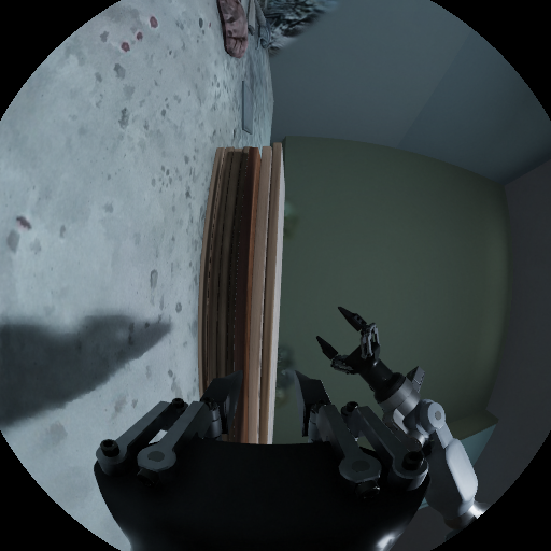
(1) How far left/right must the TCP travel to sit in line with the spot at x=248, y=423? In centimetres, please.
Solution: 3.6 centimetres left.
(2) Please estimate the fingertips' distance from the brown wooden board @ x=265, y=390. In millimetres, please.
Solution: 171 millimetres.
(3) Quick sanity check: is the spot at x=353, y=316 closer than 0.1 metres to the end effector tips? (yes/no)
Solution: No.
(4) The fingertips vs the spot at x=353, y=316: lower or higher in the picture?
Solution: Lower.
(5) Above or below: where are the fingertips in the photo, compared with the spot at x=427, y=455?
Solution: Above.
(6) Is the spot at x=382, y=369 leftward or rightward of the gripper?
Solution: Right.
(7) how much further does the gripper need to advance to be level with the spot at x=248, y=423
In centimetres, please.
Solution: 13.3 centimetres.
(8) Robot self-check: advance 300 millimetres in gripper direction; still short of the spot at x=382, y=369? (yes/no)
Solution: No.
